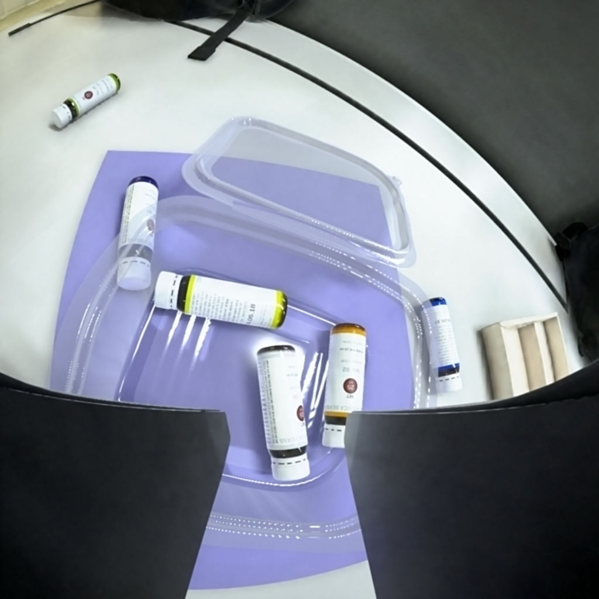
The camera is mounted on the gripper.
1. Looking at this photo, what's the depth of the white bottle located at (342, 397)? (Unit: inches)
about 6.6 inches
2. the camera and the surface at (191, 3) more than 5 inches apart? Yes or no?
yes
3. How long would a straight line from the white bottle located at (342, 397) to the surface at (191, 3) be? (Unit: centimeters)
about 58.6 centimeters
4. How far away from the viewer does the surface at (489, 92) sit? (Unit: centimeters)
about 33.7 centimeters
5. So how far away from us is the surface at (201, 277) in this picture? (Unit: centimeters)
about 16.7 centimeters
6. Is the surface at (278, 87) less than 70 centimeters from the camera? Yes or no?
yes
